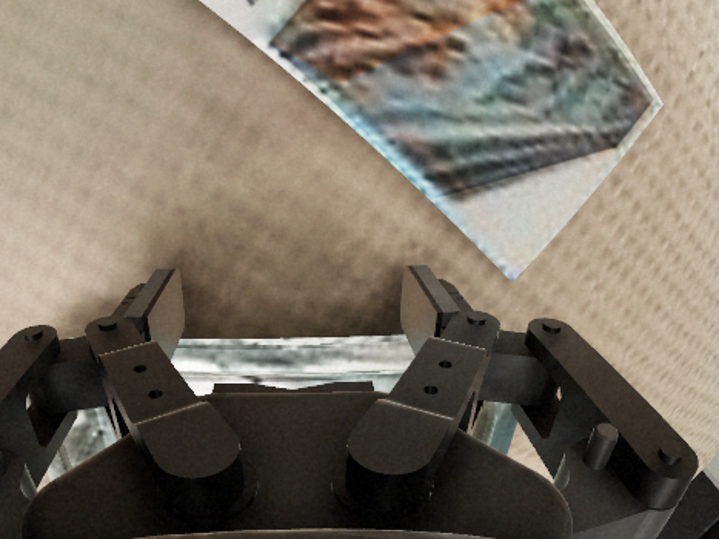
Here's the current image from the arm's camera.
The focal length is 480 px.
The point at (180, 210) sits 6 in from the camera.
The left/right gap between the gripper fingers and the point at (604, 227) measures 5 in right.
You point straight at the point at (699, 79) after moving 6 in right and 3 in up.
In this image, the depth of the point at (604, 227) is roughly 6 in.
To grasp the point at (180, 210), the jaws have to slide left.
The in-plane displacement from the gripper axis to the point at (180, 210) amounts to 1 in left and 1 in up.
